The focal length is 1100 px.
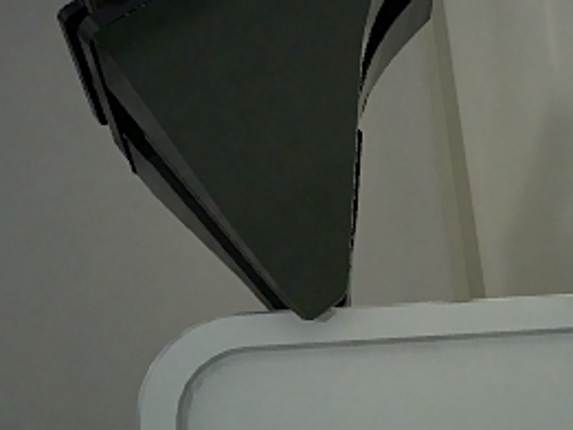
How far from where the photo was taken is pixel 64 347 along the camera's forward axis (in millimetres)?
1081

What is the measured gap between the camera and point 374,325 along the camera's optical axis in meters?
0.25

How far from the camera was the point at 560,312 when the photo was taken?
25.0cm

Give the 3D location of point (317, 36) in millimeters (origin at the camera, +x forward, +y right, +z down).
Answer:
(267, 8, -43)

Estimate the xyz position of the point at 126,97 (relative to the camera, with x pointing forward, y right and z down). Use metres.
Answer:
(0.267, -0.038, -0.028)

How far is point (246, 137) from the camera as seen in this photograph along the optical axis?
0.26 metres

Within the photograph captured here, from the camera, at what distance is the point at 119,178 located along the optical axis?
1.16 m

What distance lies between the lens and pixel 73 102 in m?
1.21

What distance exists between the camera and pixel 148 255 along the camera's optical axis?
1.12 metres

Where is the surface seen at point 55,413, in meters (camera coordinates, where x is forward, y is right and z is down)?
(1.053, -0.209, 0.182)

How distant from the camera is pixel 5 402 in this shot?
1.06m

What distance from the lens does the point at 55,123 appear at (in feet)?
3.92
